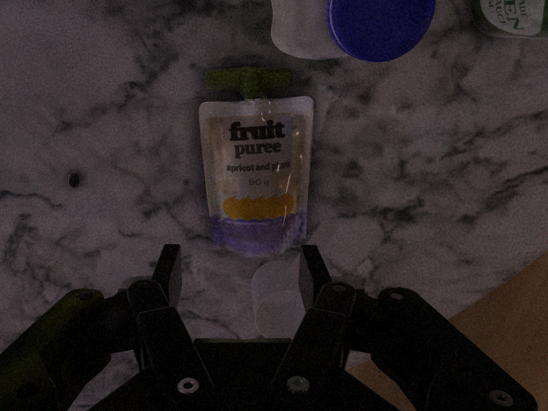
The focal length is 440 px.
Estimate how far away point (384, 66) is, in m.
0.306
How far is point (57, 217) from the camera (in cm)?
34.3
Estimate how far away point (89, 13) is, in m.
0.288
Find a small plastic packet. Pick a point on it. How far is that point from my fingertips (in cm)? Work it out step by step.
Where the fingertips would meet: pixel (241, 260), depth ≈ 20.5 cm
Small plastic packet: pixel (242, 185), depth ≈ 30.9 cm
Forward = object depth − fingertip depth = 30.9 − 20.5 = 10.4 cm
Right of the fingertips ≈ 0.1 cm
Down from the fingertips ≈ -4.2 cm
Straight-line distance = √(forward² + right² + down²) = √(10.4² + 0.1² + (-4.2)²) = 11.2 cm
